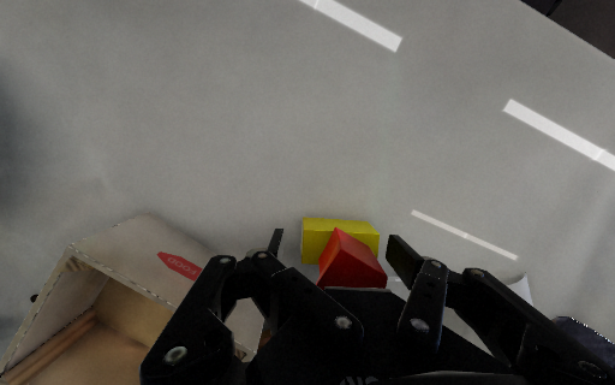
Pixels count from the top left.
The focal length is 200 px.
The arm's lateral step to align the jaws with the surface at 577,78 is 0.191m to the right.
To center the surface at 591,47 on the tool axis, the gripper moves 0.196m to the right and 0.146m up.
The off-center distance of the surface at 520,241 from the gripper centerline is 0.180m to the right.
